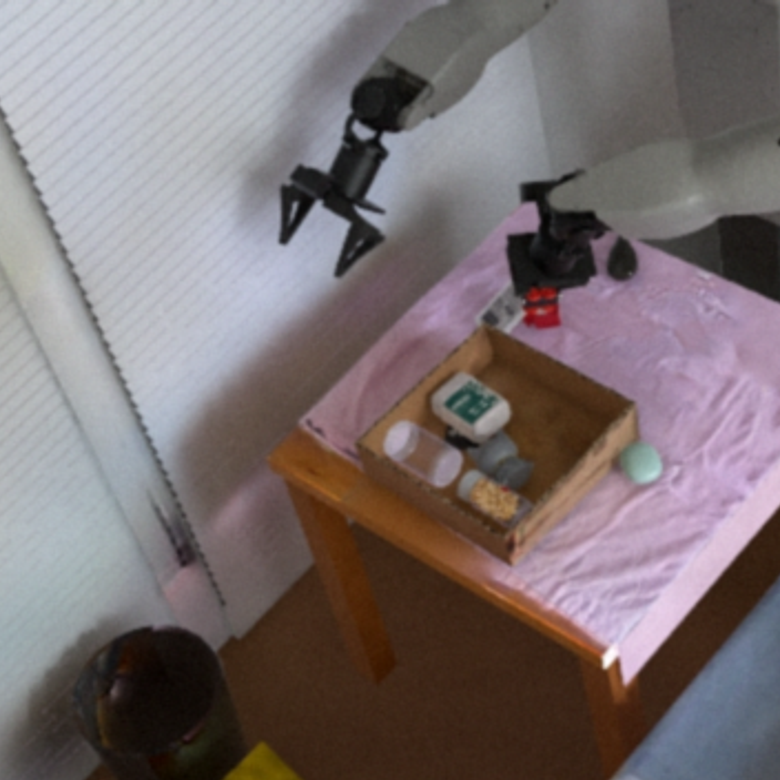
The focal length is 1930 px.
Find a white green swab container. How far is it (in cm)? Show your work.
Position in the image: (464, 415)
Endpoints: (457, 429), (495, 392)
Apparent size = √((495 - 457)² + (429 - 392)²) = 53 px
Real size ≈ 6.7 cm
Distance = focal length · real size / apparent size = 1930 · 6.7 / 53 = 244.0 cm
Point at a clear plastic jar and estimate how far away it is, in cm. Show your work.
Position in the image: (444, 466)
Endpoints: (388, 432), (456, 474)
Apparent size = √((456 - 388)² + (474 - 432)²) = 80 px
Real size ≈ 10.1 cm
Distance = focal length · real size / apparent size = 1930 · 10.1 / 80 = 243.7 cm
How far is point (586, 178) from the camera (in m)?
2.222
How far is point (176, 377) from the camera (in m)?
2.628
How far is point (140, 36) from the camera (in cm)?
230.9
